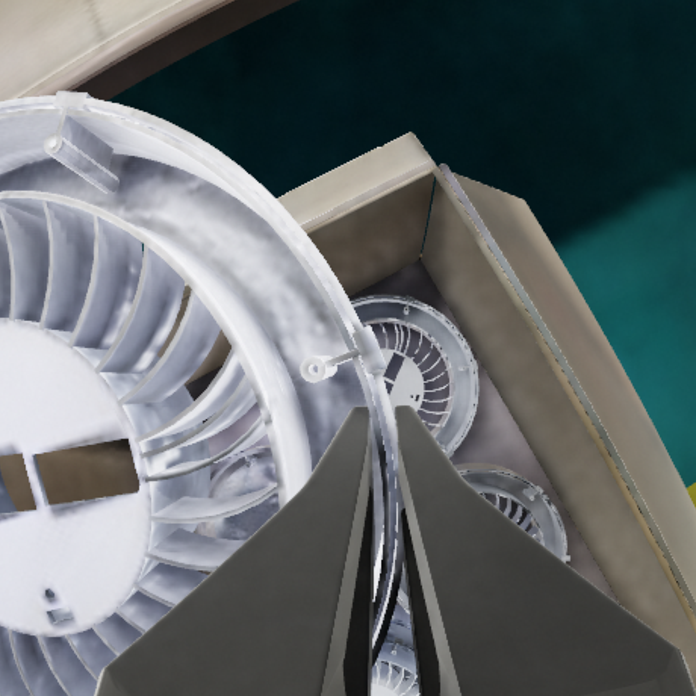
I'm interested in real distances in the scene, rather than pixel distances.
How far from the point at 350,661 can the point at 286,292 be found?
79 millimetres

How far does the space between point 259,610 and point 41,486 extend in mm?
76

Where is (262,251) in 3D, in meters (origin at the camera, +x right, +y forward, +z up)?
(-0.020, 0.134, 0.022)

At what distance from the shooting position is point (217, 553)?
0.115 m

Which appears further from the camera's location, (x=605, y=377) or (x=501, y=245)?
(x=605, y=377)

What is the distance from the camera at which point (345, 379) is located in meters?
0.133

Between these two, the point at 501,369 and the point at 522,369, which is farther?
the point at 501,369

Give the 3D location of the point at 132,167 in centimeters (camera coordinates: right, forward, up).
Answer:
(-5.4, 13.6, 4.3)

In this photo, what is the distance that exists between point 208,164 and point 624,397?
1.131 feet

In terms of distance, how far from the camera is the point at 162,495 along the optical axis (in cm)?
11.2

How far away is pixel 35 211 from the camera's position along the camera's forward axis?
119 mm

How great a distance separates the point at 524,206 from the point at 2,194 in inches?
14.68

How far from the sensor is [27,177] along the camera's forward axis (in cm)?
13.7

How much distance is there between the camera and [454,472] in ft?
0.267

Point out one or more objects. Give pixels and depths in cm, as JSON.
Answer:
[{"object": "round housing", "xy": [462, 354], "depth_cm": 52.4}]

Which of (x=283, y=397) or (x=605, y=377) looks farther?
(x=605, y=377)

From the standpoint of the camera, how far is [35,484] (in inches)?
4.22

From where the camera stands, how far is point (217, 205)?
135 millimetres
